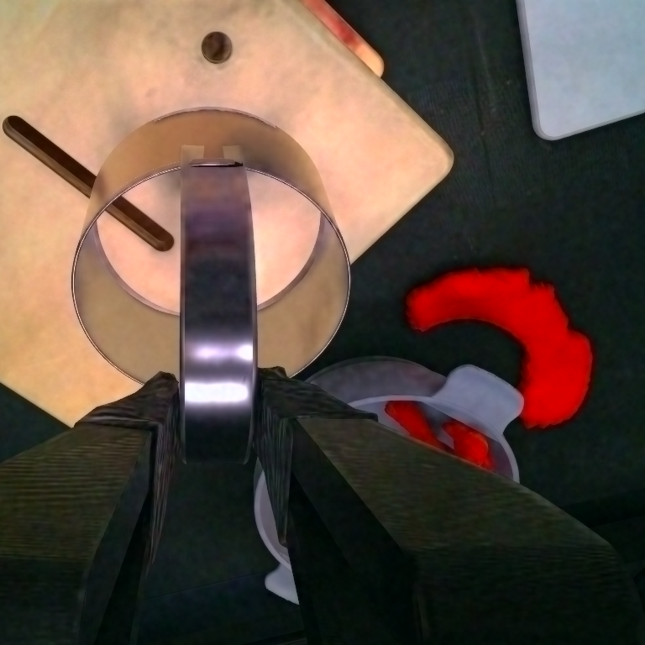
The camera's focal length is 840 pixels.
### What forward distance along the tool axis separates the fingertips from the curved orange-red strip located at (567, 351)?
203 mm.

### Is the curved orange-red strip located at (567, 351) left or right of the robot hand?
Right.

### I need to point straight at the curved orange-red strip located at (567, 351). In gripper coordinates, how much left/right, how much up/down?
169 mm to the right, then 128 mm down.

